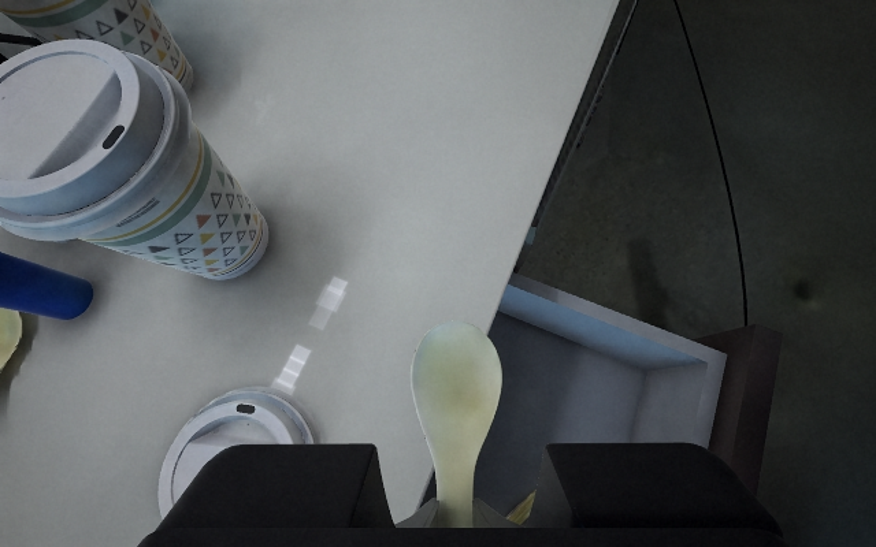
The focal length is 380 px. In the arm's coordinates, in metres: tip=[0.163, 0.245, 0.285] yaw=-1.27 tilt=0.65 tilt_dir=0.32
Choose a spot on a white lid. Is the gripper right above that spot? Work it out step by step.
White lid: pixel (107, 107)
Where the gripper would land: (454, 439)
Gap right in the picture ≈ -0.139 m
Gap up in the picture ≈ 0.151 m
Picture right, in the arm's axes = (cos(yaw), sin(yaw)) = (cos(-1.27), sin(-1.27)) = (0.296, -0.955)
Picture up, in the arm's axes = (-sin(yaw), cos(yaw)) = (0.955, 0.296)
Move = gap right * picture right + gap up * picture up = -0.139 * (0.296, -0.955) + 0.151 * (0.955, 0.296) = (0.103, 0.177) m
Target = tip + move = (0.163, 0.245) + (0.103, 0.177) = (0.266, 0.422) m
Distance to move = sqrt(0.103^2 + 0.177^2) = 0.205 m
Lined up (within 0.02 m)? 0.205 >= 0.02, so no
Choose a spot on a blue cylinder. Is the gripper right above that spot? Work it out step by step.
Blue cylinder: pixel (63, 298)
Where the gripper would land: (454, 439)
Gap right in the picture ≈ -0.244 m
Gap up in the picture ≈ 0.099 m
Picture right, in the arm's axes = (cos(yaw), sin(yaw)) = (cos(-1.27), sin(-1.27)) = (0.296, -0.955)
Picture up, in the arm's axes = (-sin(yaw), cos(yaw)) = (0.955, 0.296)
Move = gap right * picture right + gap up * picture up = -0.244 * (0.296, -0.955) + 0.099 * (0.955, 0.296) = (0.022, 0.262) m
Target = tip + move = (0.163, 0.245) + (0.022, 0.262) = (0.185, 0.507) m
Distance to move = sqrt(0.022^2 + 0.262^2) = 0.263 m
Lined up (within 0.02 m)? 0.263 >= 0.02, so no
